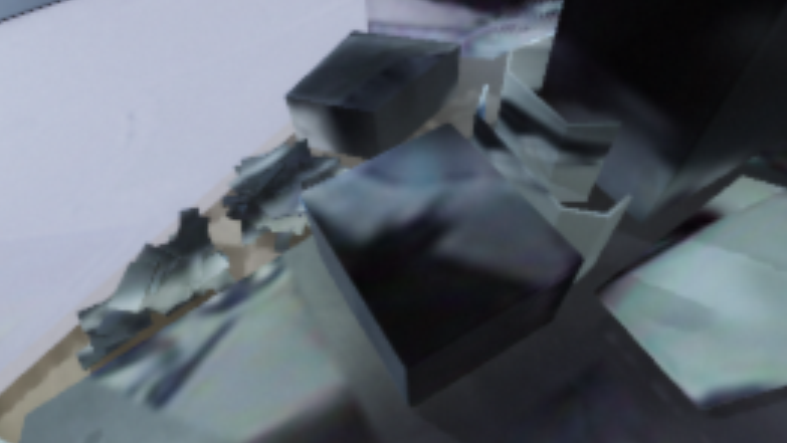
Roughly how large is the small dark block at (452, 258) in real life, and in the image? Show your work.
Physical size ~ 4.2 cm
Endpoints: (388, 150), (505, 349)
Size in pixels = sqrt((505 - 388)**2 + (349 - 150)**2) = 231 px
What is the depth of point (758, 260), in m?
0.09
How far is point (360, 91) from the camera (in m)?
0.12
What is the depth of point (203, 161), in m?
0.13
